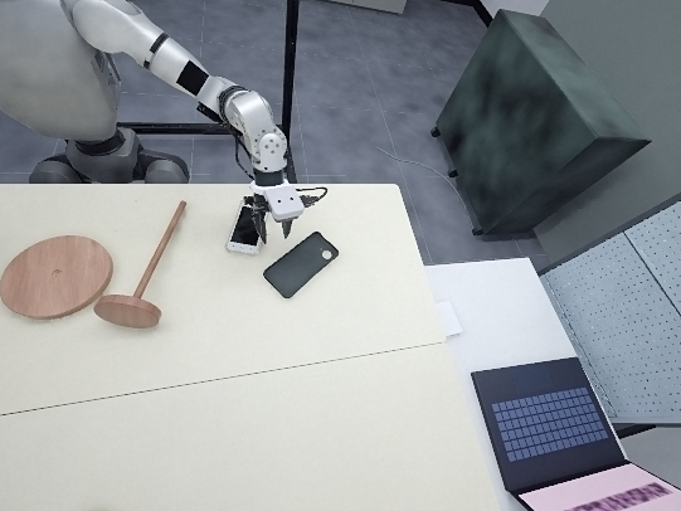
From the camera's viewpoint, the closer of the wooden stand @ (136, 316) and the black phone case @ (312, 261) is the wooden stand.
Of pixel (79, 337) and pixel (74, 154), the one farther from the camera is pixel (74, 154).
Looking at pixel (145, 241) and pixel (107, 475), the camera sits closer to pixel (107, 475).
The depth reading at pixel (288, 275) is 62.3 cm.
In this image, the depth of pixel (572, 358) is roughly 81.6 cm.
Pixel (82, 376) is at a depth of 49.5 cm.
